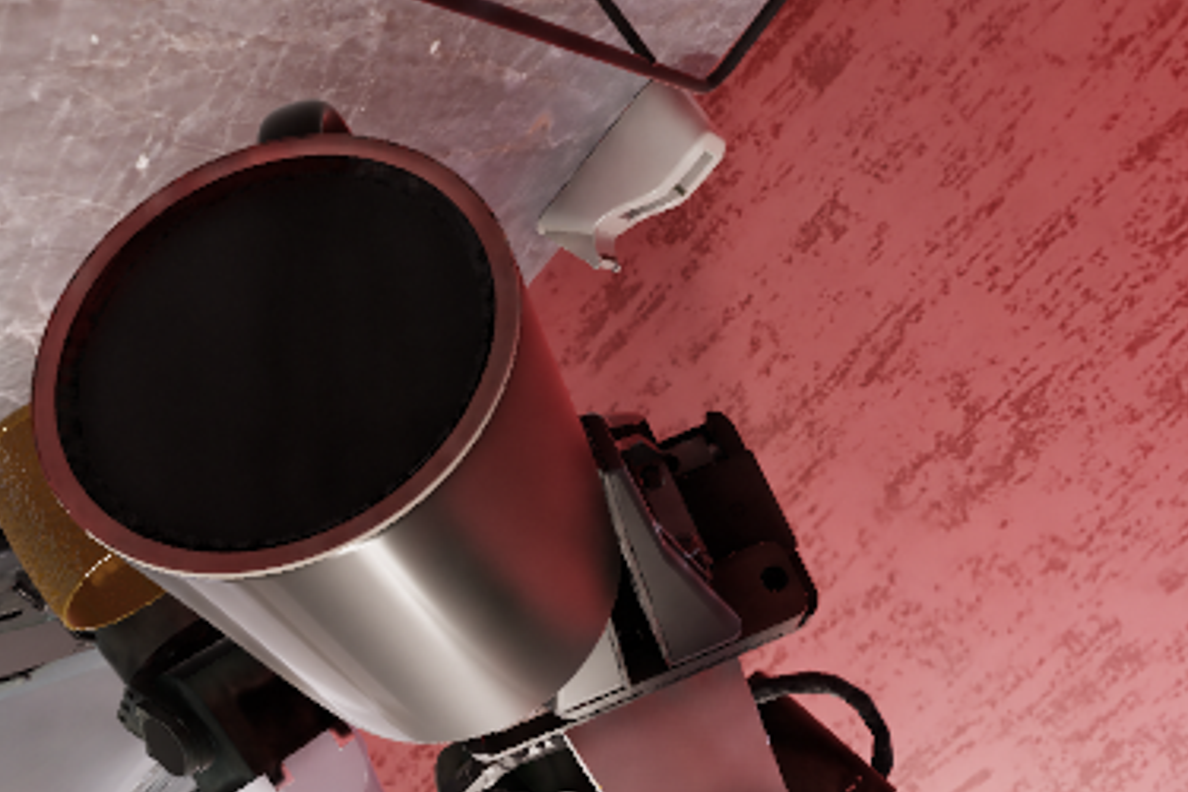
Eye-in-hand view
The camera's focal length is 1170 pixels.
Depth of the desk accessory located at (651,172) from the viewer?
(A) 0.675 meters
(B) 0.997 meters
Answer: (A)
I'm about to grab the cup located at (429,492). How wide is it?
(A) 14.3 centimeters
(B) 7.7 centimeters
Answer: (B)
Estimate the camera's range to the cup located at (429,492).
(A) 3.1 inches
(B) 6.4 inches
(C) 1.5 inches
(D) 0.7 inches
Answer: (B)
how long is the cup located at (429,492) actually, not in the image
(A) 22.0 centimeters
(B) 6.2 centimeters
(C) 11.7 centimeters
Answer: (C)
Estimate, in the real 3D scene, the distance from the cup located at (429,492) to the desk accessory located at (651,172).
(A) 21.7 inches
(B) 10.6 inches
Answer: (A)
